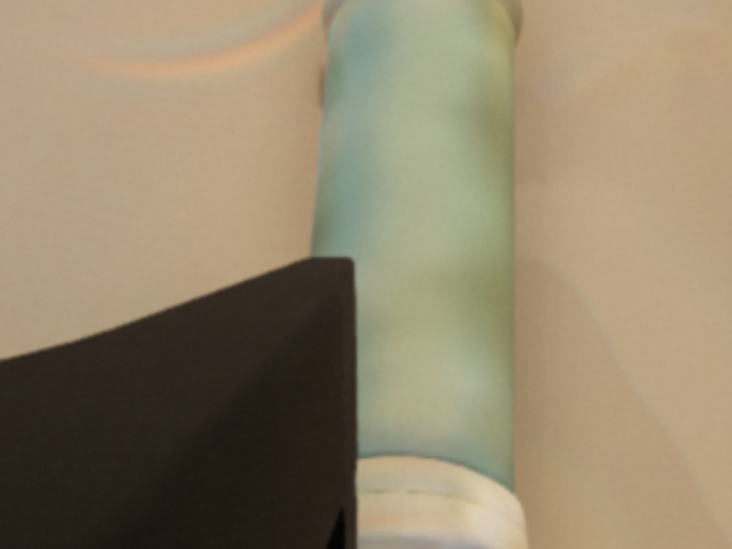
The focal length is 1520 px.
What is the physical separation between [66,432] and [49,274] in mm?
100

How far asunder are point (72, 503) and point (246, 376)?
0.014m

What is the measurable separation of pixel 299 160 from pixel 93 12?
2.7cm

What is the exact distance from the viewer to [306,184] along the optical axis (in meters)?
0.135

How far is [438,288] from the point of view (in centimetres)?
10.9

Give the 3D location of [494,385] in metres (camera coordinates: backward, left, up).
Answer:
(-0.108, -0.009, -0.008)

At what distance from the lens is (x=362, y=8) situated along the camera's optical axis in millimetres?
126

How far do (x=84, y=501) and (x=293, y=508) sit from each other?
2.1 cm

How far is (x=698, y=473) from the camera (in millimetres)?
119

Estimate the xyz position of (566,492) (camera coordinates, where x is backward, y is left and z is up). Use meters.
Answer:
(-0.119, -0.016, -0.017)

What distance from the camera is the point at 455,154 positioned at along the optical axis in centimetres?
11.6

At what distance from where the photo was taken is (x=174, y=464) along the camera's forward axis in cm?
3.0

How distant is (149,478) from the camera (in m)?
0.028

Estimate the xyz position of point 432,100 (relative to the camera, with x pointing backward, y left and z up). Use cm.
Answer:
(-11.8, -0.5, 1.4)

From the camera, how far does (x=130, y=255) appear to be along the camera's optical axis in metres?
0.132

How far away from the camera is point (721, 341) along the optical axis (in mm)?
126
